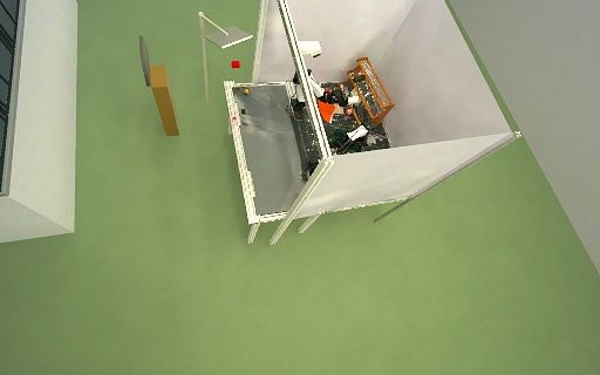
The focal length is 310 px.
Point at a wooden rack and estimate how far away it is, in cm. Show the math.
Location: (372, 106)
Opposite edges: (350, 70), (380, 122)
Size in the image = √((380 - 350)² + (122 - 70)²) = 60 px
Physical size ≈ 52.8 cm
Distance = focal length × physical size / size in the image = 310 × 52.8 / 60 = 272.8 cm
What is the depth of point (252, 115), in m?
2.49
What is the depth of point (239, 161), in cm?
232.9
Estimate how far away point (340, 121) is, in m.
2.66
